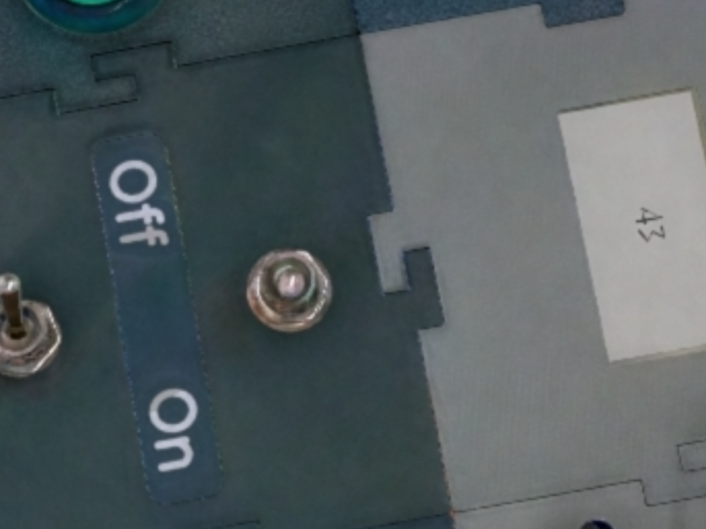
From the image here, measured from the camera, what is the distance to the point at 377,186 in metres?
0.71

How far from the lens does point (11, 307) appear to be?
0.69m

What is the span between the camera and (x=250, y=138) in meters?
0.71

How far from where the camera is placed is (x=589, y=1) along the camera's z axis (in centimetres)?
72.2

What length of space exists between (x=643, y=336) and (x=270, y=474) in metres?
0.08

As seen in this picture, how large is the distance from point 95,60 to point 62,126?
1.5cm

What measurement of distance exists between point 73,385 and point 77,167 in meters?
0.04

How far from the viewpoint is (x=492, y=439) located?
699 millimetres

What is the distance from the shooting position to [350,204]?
0.71m

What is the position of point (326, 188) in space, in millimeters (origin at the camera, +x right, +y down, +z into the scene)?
(-5, -15, 712)

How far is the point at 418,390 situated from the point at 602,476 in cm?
4.0

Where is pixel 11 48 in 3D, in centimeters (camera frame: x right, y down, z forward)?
(-6.9, -4.3, 72.0)

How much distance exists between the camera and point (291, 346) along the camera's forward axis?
2.311ft

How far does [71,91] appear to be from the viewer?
718mm

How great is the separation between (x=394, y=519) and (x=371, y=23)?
101mm

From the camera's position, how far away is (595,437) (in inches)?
27.53

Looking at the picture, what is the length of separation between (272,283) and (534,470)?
0.06 m

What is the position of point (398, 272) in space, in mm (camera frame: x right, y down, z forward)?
(9, 2, 708)
